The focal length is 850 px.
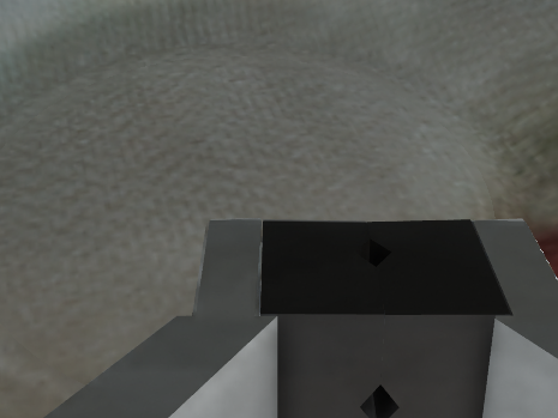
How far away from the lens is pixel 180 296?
0.15 metres

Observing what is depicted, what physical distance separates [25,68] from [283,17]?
0.223 ft

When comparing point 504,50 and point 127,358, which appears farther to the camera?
point 504,50

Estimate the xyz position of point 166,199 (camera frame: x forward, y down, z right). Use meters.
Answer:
(0.174, -0.002, -0.023)

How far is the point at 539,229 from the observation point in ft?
0.56

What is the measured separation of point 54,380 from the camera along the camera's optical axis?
14.1 centimetres

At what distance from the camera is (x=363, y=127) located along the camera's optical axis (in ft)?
0.64

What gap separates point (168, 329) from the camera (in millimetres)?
62

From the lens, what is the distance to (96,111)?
19.6cm

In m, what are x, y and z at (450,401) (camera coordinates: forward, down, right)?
(0.068, 0.015, 0.013)

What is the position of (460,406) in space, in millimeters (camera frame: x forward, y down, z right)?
(69, 15, 14)

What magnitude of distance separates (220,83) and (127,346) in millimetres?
81

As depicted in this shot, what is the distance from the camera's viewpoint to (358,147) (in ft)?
0.62

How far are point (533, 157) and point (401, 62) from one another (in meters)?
0.04

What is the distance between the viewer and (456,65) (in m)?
0.21

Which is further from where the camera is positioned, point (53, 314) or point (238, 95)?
point (238, 95)

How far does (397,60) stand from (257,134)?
4.6cm

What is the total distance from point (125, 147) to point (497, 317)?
13.4 cm

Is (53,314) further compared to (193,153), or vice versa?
(193,153)

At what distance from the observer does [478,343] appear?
6.6 centimetres

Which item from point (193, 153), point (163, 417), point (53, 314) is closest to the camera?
point (163, 417)

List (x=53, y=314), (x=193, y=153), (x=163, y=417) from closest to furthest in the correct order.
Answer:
(x=163, y=417)
(x=53, y=314)
(x=193, y=153)
